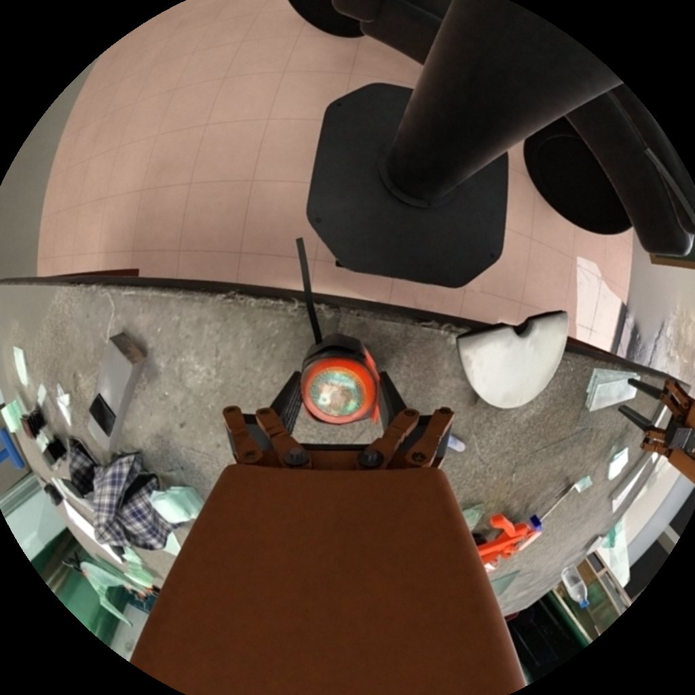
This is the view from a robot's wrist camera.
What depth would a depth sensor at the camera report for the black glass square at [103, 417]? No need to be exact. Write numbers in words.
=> Twenty-three centimetres.
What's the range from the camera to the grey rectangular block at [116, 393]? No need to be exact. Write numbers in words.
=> Twenty-three centimetres.
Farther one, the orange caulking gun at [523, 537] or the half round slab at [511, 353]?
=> The orange caulking gun.
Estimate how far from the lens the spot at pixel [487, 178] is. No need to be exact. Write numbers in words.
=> Forty-eight centimetres.
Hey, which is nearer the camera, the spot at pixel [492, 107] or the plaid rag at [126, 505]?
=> The spot at pixel [492, 107].
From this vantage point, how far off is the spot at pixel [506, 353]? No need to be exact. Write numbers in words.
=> Twenty-three centimetres.
